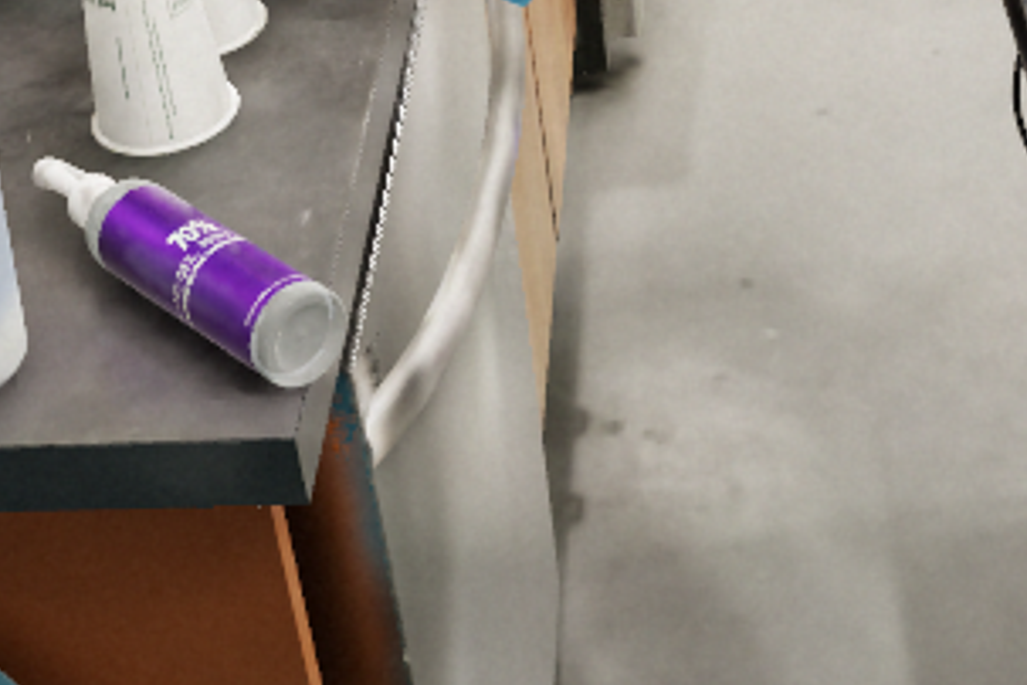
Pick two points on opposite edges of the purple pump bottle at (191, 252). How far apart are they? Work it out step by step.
Real span: about 4.7 cm
Edges: (159, 304), (213, 218)
Apparent span = sqrt((213 - 159)^2 + (304 - 218)^2) = 102 px
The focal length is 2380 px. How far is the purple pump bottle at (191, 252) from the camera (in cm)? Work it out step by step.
Depth = focal length * real span / apparent span = 2380 * 4.7 / 102 = 109.7 cm
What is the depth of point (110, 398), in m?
1.074
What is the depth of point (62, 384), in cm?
108.8
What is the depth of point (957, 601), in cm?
204.9
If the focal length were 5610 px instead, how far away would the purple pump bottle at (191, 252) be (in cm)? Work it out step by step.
Depth = focal length * real span / apparent span = 5610 * 4.7 / 102 = 258.5 cm
